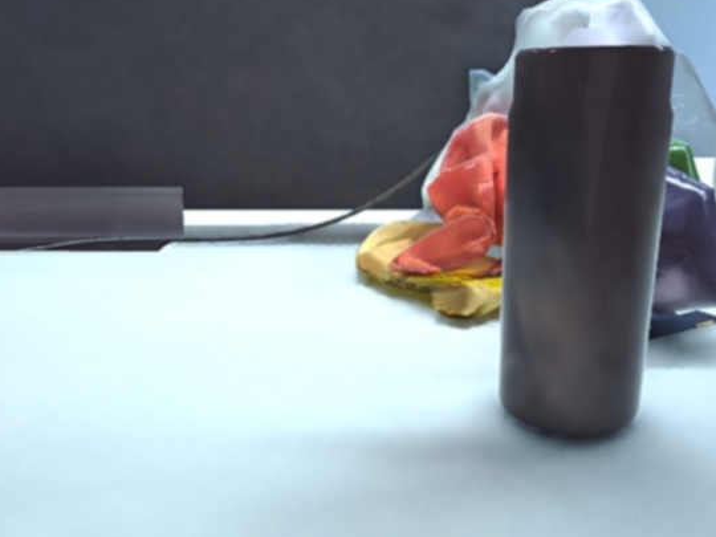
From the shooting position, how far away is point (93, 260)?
675 millimetres

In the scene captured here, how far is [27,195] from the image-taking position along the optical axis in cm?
79.3

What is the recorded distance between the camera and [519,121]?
306mm

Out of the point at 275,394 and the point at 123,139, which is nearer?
the point at 275,394

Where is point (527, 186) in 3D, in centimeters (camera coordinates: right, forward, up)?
(7.7, 30.7, 3.7)

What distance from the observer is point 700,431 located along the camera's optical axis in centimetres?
32.7

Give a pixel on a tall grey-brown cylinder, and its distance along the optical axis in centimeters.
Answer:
(592, 279), 30.0 centimeters

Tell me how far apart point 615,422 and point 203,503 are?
0.193m

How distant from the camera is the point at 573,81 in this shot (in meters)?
0.283

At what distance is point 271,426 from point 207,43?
1.839 feet

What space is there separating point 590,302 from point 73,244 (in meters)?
0.595

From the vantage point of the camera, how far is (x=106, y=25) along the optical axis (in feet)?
2.549

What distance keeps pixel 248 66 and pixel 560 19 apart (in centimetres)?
34.4

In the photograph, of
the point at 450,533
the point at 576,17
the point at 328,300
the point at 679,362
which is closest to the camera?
the point at 450,533

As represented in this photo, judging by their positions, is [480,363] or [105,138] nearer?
[480,363]

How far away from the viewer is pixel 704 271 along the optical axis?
411 millimetres

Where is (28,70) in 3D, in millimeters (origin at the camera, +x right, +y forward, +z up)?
(-379, 796, 227)

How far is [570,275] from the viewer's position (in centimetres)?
30.2
